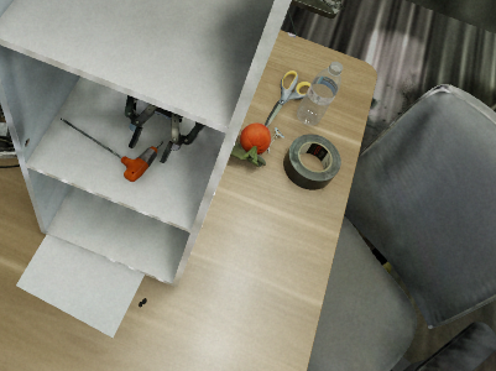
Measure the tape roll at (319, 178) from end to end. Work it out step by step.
True span ~ 13.8 cm
Edges: (292, 181), (331, 142)
Apparent span = sqrt((331 - 292)**2 + (181 - 142)**2) = 55 px
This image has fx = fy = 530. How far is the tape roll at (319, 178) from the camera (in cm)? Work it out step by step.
Distance = focal length * true span / apparent span = 530 * 13.8 / 55 = 133.0 cm
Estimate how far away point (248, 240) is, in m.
1.18
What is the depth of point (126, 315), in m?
1.07
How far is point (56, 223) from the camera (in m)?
1.12
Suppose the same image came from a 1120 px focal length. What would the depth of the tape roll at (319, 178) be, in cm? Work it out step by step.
Distance = focal length * true span / apparent span = 1120 * 13.8 / 55 = 281.0 cm
